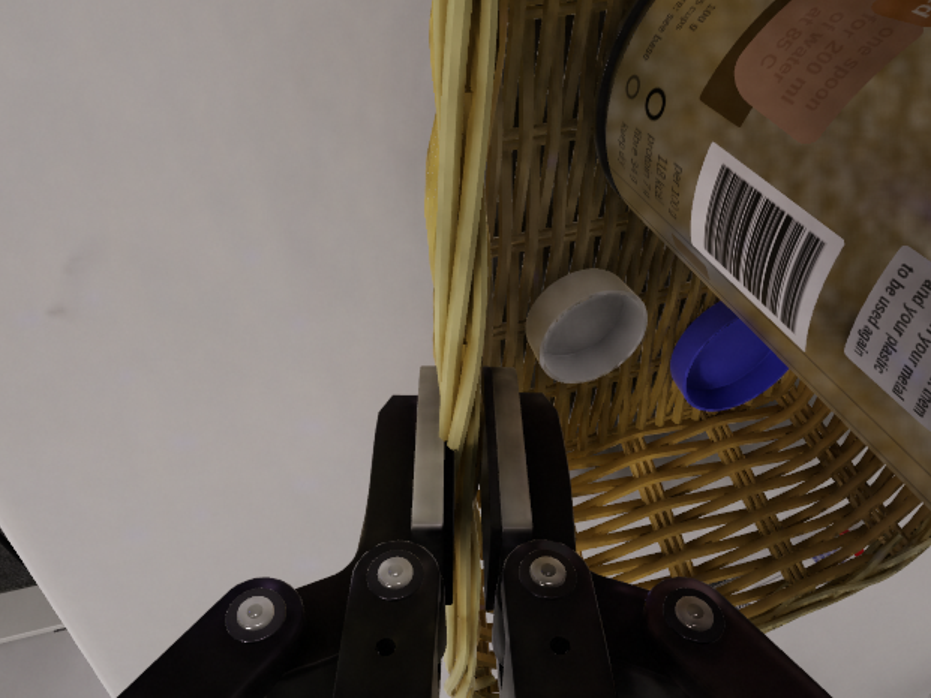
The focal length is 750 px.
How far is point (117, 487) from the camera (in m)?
0.21
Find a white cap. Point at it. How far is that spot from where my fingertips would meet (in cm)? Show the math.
Where the fingertips would meet: at (465, 401), depth ≈ 14.2 cm
White cap: at (577, 313), depth ≈ 19.5 cm
Ahead = object depth - fingertip depth = 19.5 - 14.2 = 5.3 cm
Right of the fingertips ≈ 3.1 cm
Down from the fingertips ≈ -1.8 cm
Total distance = √(ahead² + right² + down²) = √(5.3² + 3.1² + (-1.8)²) = 6.4 cm
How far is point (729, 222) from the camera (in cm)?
12.3
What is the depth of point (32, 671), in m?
1.42
